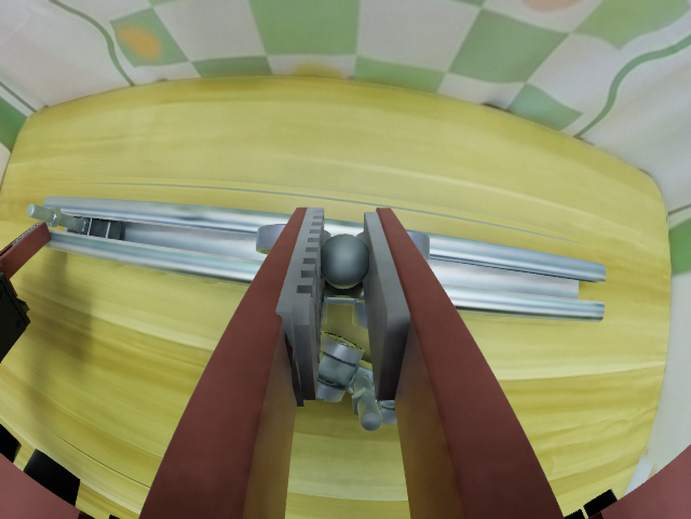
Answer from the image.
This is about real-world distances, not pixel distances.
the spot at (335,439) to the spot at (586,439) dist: 28.6 cm
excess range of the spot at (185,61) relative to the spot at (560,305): 3.9 cm
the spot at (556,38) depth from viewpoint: 15.3 cm
